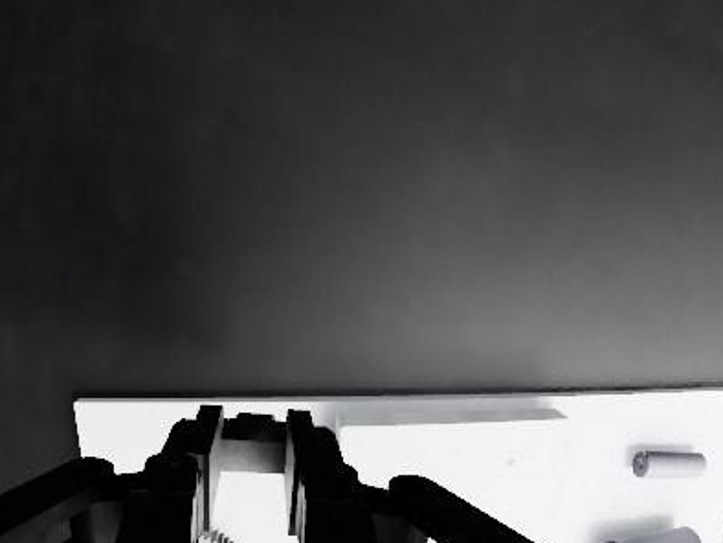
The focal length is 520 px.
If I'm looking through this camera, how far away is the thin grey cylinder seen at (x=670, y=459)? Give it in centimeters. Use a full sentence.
The depth of the thin grey cylinder seen at (x=670, y=459) is 22.8 cm.

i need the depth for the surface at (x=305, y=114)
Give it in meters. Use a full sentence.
Relative to the camera, the surface at (x=305, y=114) sits at a depth of 0.203 m.

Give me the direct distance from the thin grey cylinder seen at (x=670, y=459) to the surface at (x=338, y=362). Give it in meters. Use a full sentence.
The surface at (x=338, y=362) lies at a distance from the thin grey cylinder seen at (x=670, y=459) of about 0.184 m.

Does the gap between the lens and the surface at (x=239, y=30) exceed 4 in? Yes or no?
yes

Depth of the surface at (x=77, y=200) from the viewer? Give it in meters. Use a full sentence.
The surface at (x=77, y=200) appears at a camera distance of 0.191 m.

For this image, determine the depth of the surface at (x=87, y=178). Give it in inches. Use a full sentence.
The surface at (x=87, y=178) lies at roughly 7.5 in from the camera.

